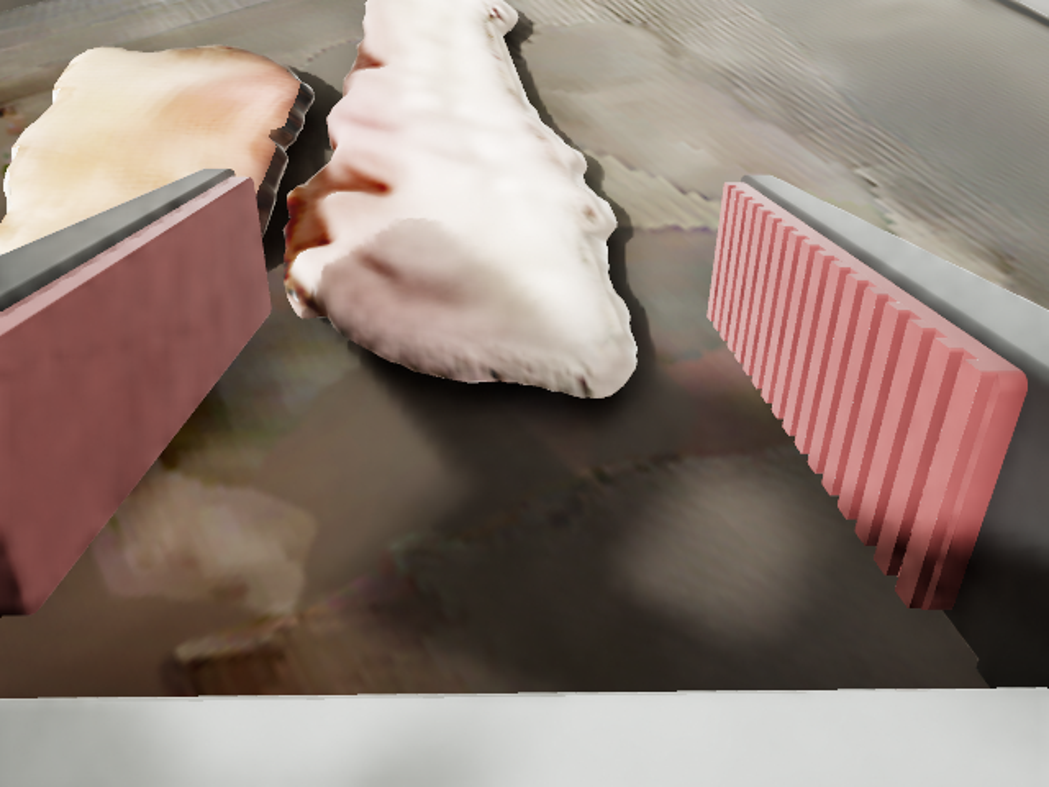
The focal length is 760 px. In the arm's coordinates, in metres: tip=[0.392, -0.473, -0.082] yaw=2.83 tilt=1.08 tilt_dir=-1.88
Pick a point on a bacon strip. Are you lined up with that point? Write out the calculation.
Bacon strip: at (395, 223)
Where the gripper would land if lowered straight down: (491, 288)
Gap right in the picture: about -0.019 m
Gap up in the picture: about 0.016 m
Picture right, in the arm's axes = (cos(yaw), sin(yaw)) = (cos(2.83), sin(2.83)) = (-0.952, 0.307)
Picture up, in the arm's axes = (-sin(yaw), cos(yaw)) = (-0.307, -0.952)
Move = gap right * picture right + gap up * picture up = -0.019 * (-0.952, 0.307) + 0.016 * (-0.307, -0.952) = (0.013, -0.021) m
Target = tip + move = (0.392, -0.473) + (0.013, -0.021) = (0.405, -0.494) m
Length of the move = sqrt(0.013^2 + (-0.021)^2) = 0.025 m
Lined up (within 0.02 m)? 0.025 >= 0.02, so no
